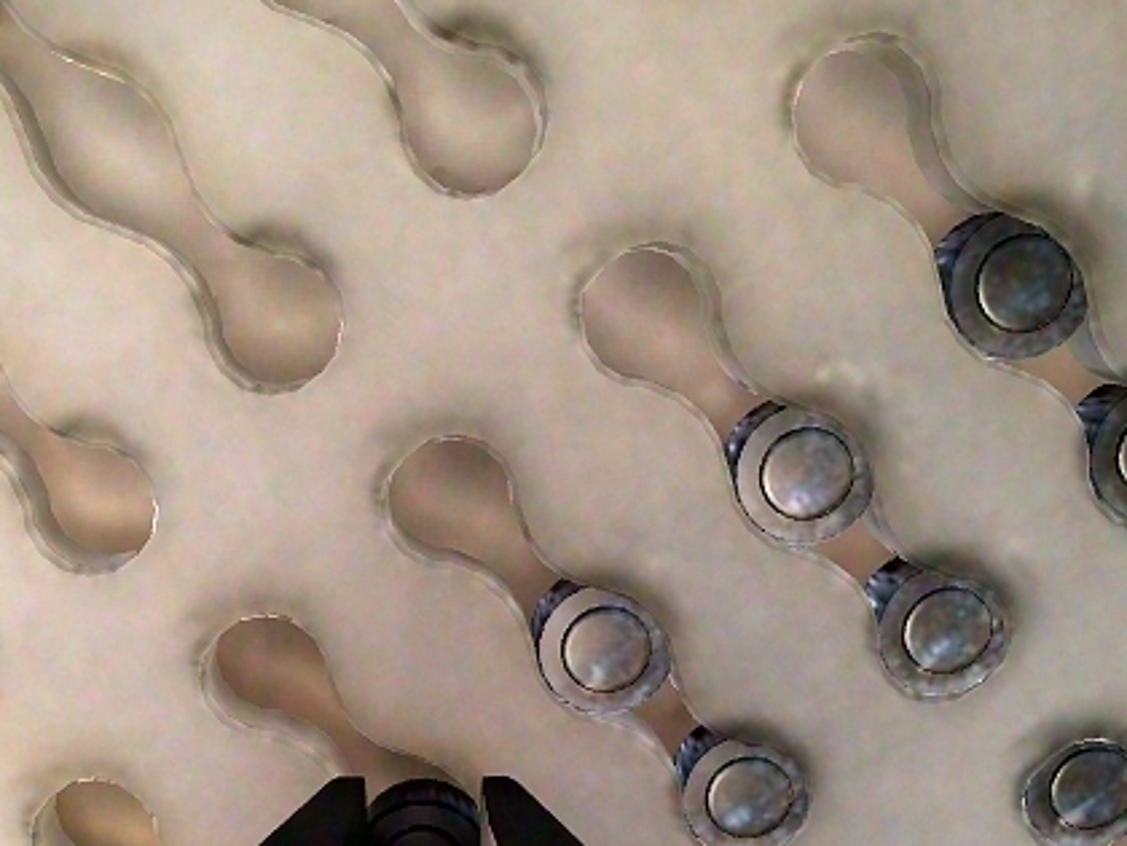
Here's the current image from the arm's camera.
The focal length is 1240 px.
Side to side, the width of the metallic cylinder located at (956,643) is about 0.01 metres.
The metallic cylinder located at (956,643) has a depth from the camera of 0.11 metres.
